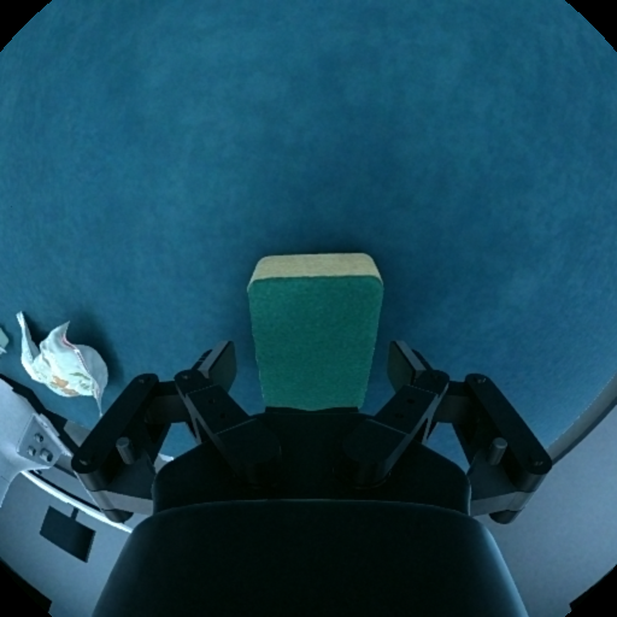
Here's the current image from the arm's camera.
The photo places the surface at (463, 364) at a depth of eight inches.
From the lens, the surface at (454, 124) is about four inches away.
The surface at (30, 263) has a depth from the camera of six inches.
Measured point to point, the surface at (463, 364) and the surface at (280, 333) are six inches apart.
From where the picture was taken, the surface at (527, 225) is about five inches away.
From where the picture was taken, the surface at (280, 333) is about six inches away.
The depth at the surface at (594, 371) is nine inches.
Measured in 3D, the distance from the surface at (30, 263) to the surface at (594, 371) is twenty-five inches.
